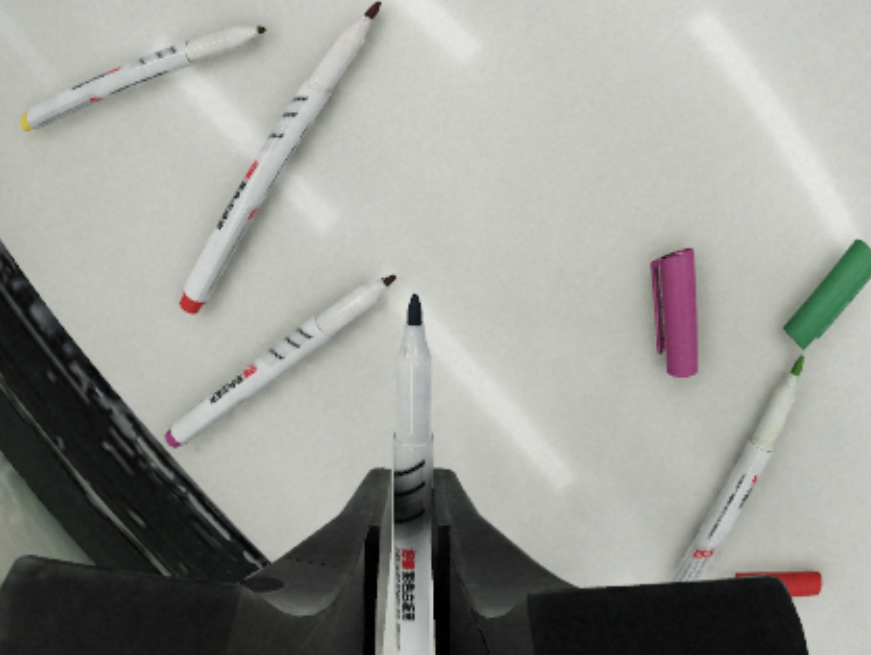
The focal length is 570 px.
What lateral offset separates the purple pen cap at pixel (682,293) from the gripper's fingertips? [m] Right by 0.082 meters.
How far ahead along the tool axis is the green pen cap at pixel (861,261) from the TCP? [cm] Approximately 4.7 centimeters.
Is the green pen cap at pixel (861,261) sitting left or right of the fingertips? Right.
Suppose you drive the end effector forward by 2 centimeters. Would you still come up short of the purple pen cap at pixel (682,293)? Yes.
